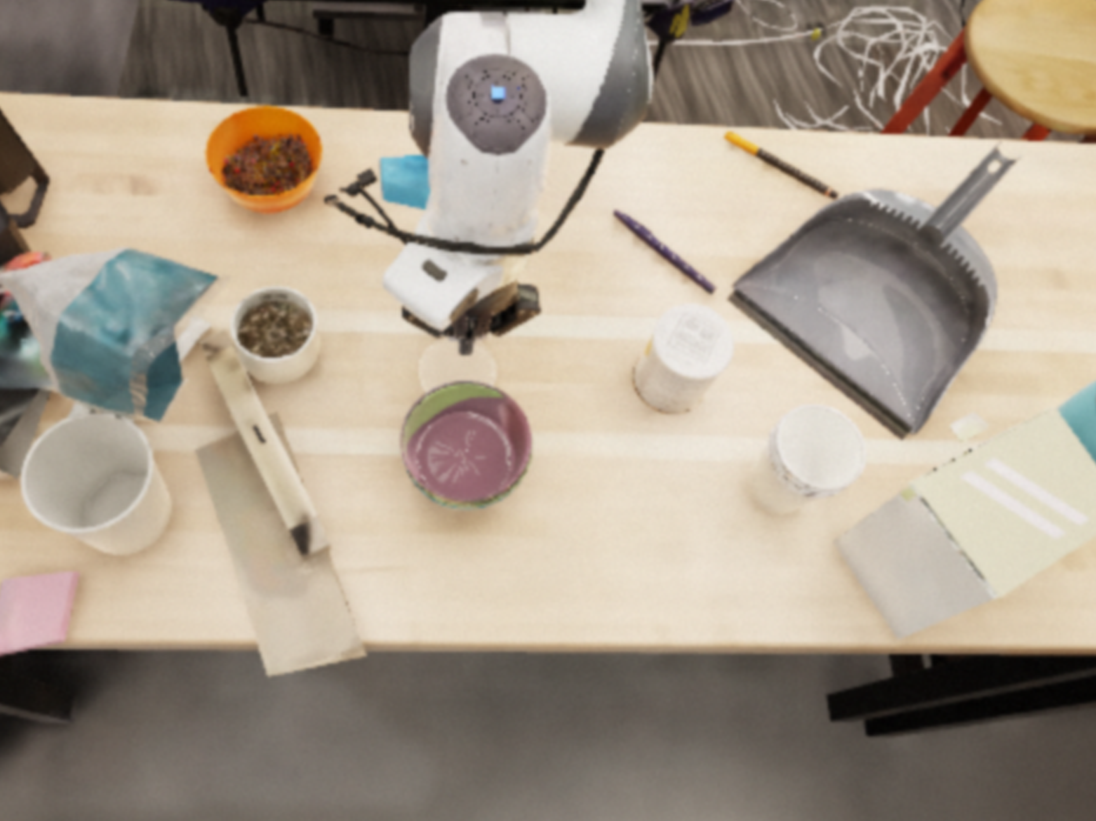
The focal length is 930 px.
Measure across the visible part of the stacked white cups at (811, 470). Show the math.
Actual size ≈ 7.4 cm
Opposite edges: (771, 430), (834, 493)
Apparent size = √((834 − 771)² + (493 − 430)²) = 89 px
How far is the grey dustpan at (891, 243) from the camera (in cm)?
94.4
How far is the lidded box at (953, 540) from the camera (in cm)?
78.4
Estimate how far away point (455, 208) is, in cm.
65.6
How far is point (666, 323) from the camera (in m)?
0.87
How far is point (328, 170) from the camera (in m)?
1.02
